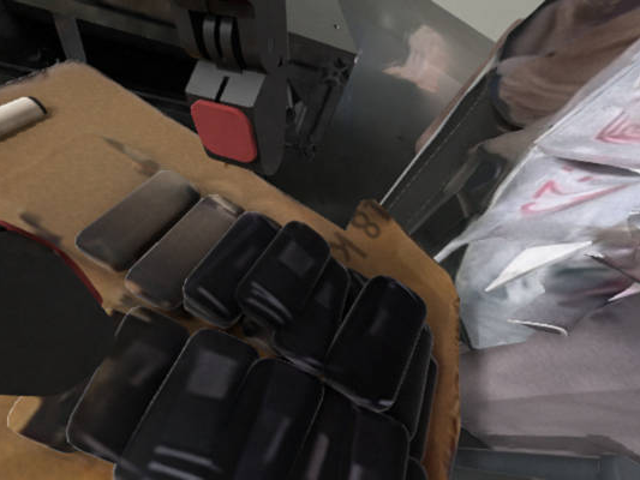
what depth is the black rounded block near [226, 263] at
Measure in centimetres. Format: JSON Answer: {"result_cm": 17.9}
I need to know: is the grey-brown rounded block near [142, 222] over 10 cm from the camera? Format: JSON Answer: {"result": true}
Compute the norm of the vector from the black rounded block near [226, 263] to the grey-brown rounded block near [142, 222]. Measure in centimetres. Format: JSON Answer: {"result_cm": 6.9}
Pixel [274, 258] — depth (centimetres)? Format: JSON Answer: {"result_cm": 18.8}
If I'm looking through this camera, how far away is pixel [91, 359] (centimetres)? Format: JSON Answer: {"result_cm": 9.4}
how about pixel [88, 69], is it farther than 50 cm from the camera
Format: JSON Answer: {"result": false}
